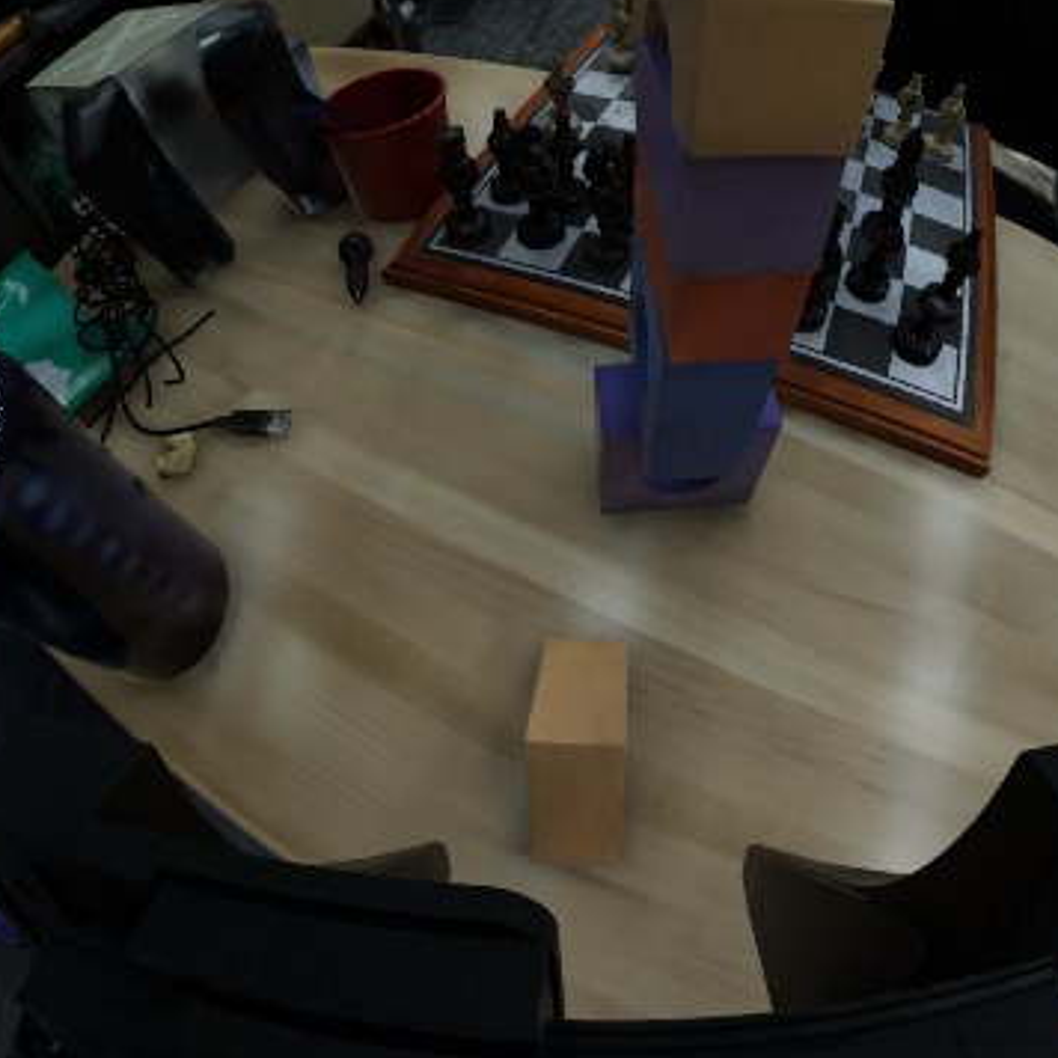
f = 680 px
To fit around the rectangular block at pixel column 589, row 806, the fingers should spread 36 millimeters.
